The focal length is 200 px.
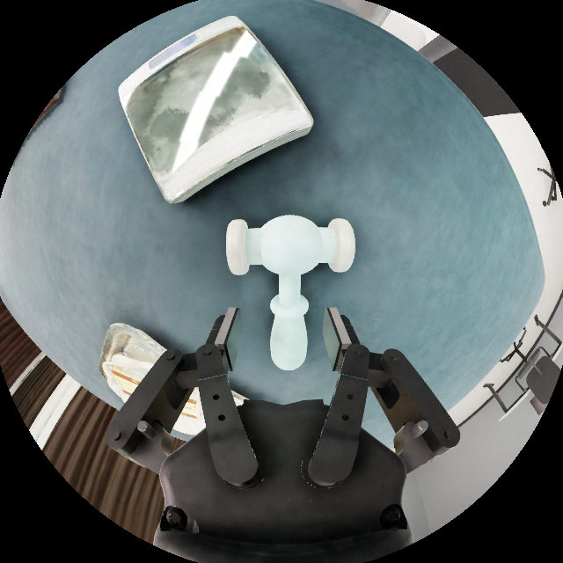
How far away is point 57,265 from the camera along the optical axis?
140mm

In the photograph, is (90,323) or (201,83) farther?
(90,323)

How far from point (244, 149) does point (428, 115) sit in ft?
0.482

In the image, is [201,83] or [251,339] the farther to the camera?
[251,339]

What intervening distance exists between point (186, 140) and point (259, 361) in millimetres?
193

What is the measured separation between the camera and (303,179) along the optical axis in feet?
0.391

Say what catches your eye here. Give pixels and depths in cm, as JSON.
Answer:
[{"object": "digital scale", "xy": [194, 135], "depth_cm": 9.0}, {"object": "light blue toy hammer", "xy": [298, 235], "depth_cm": 10.2}]

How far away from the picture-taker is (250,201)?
4.93 inches

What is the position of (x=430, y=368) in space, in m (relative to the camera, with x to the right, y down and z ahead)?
(0.207, 0.120, 0.209)

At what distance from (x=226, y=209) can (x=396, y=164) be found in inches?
4.92

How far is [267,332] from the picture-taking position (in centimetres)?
17.2

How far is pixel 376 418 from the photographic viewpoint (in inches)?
10.37

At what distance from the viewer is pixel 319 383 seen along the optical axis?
20.7cm

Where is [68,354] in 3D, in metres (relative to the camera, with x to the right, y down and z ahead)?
(-0.419, 0.143, 0.217)

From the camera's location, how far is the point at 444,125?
0.090 meters

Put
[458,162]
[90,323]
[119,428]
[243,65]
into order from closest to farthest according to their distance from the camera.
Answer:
1. [119,428]
2. [243,65]
3. [458,162]
4. [90,323]

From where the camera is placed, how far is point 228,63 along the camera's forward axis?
68 millimetres

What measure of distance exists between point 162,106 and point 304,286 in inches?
6.51
